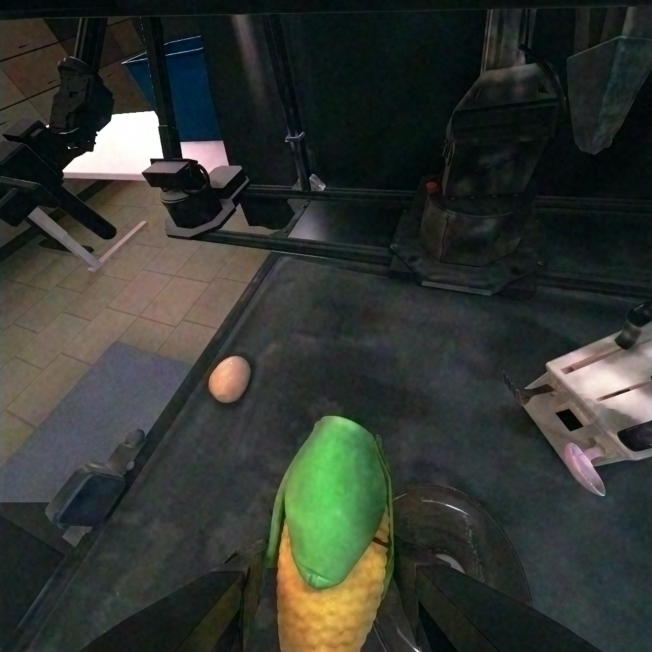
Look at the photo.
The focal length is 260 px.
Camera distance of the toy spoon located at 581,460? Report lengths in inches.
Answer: 7.5 in
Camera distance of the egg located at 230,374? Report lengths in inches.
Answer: 12.1 in
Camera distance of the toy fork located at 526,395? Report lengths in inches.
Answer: 8.6 in
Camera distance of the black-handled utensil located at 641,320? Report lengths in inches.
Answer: 5.4 in
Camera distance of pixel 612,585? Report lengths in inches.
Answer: 7.8 in
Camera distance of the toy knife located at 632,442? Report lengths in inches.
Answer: 4.9 in
